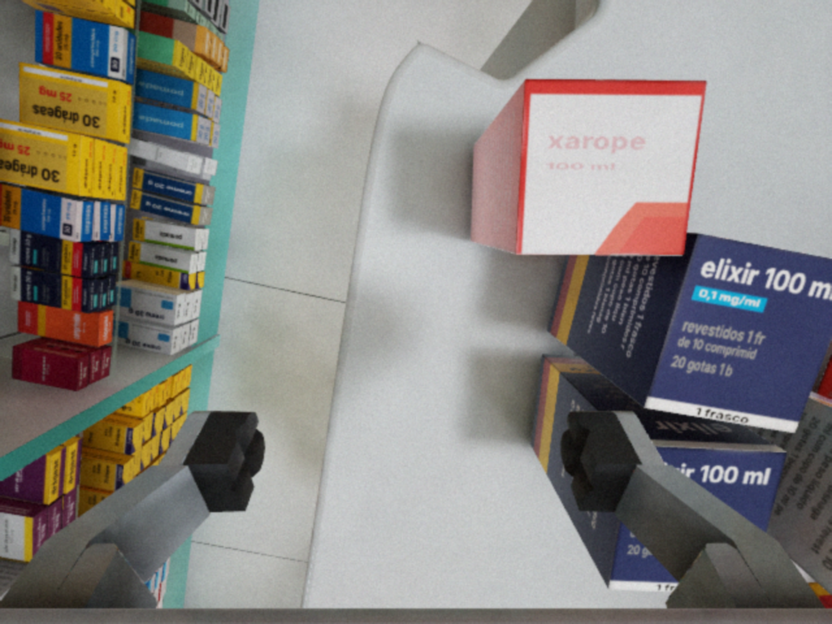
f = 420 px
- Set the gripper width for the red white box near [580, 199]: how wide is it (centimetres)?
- 5.7 centimetres
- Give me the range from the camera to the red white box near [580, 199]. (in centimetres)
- 14.6 centimetres
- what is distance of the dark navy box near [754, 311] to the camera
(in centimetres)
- 15.3 centimetres
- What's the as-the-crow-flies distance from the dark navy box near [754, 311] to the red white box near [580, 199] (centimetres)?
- 7.7 centimetres
